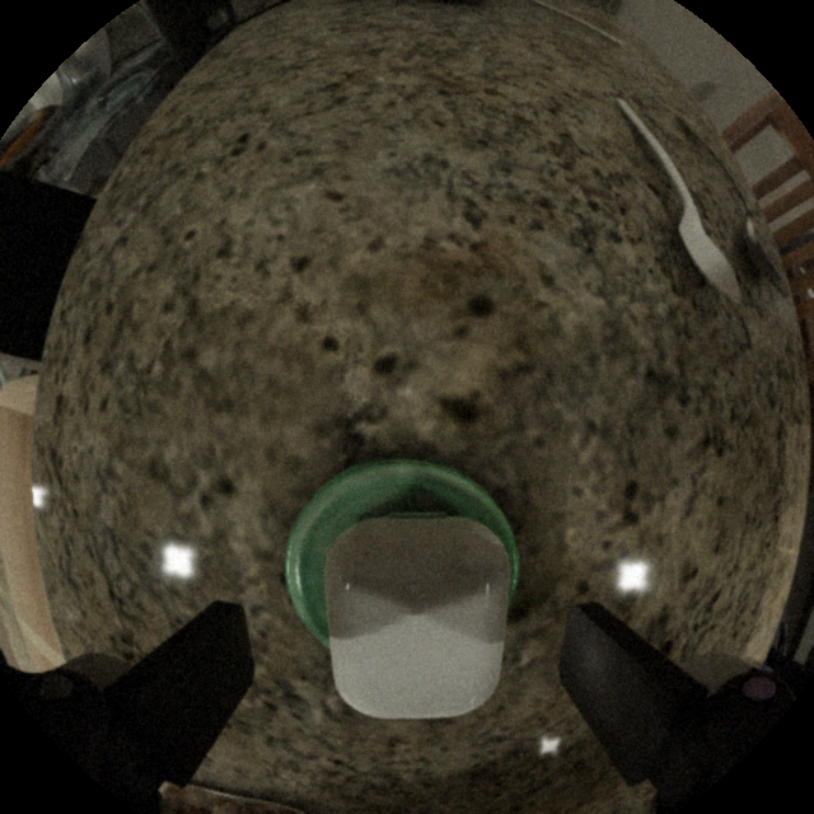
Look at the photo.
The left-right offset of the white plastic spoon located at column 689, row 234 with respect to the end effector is 147 mm to the right.
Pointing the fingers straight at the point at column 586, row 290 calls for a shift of 69 mm to the right and 102 mm up.
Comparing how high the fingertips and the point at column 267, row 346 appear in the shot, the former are lower.
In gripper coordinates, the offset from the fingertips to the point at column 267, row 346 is 48 mm to the left, 78 mm up and 37 mm forward.
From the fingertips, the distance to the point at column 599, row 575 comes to 81 mm.
